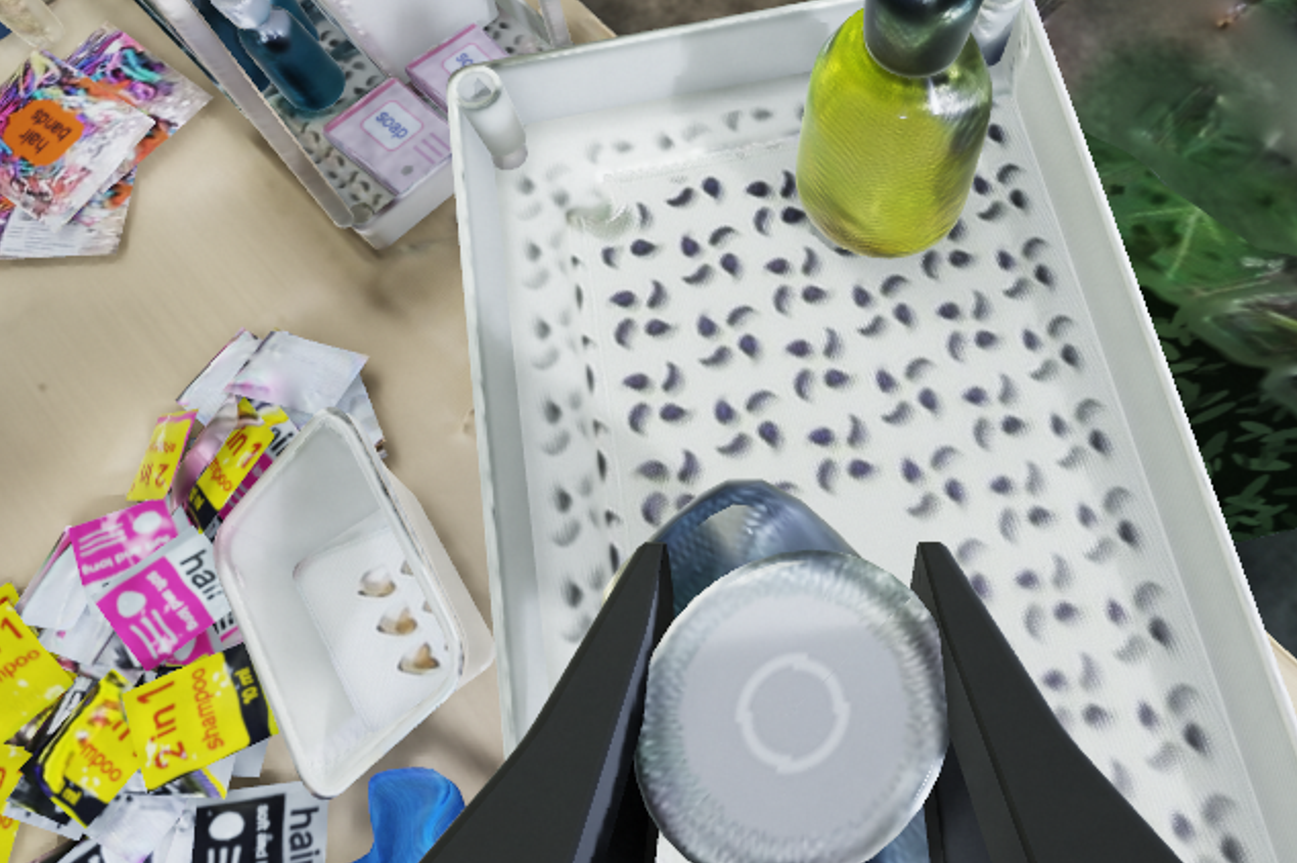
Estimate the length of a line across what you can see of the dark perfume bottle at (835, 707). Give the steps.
Actual size ~ 3.1 cm
Opposite edges: (646, 697), (946, 714)
Apparent size = sqrt((946 - 646)**2 + (714 - 697)**2) = 300 px
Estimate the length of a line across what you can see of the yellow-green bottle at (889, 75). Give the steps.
Actual size ~ 4.3 cm
Opposite edges: (814, 63), (992, 92)
Apparent size = sqrt((992 - 814)**2 + (92 - 63)**2) = 180 px
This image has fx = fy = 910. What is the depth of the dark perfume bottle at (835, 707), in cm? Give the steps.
Distance = focal length * actual size / apparent size = 910 * 3.1 / 300 = 9.4 cm
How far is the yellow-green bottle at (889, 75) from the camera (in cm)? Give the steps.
Distance = focal length * actual size / apparent size = 910 * 4.3 / 180 = 21.7 cm
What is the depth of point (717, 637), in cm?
9.5
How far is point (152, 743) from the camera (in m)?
0.41
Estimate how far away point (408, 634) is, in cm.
45.4
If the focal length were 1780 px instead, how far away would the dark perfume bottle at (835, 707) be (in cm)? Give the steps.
Distance = focal length * actual size / apparent size = 1780 * 3.1 / 300 = 18.4 cm
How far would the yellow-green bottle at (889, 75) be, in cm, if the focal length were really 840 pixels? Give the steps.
Distance = focal length * actual size / apparent size = 840 * 4.3 / 180 = 20.1 cm
